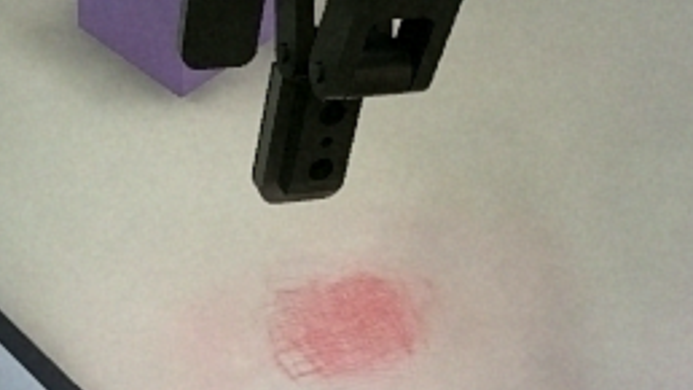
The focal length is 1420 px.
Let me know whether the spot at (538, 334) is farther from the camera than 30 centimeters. yes
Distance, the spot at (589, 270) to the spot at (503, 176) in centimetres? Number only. 5.5
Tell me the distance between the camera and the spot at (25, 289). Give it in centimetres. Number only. 52.3
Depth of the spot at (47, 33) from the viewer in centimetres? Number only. 62.4
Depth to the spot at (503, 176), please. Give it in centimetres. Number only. 59.1
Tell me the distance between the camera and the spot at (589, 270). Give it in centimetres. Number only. 56.0
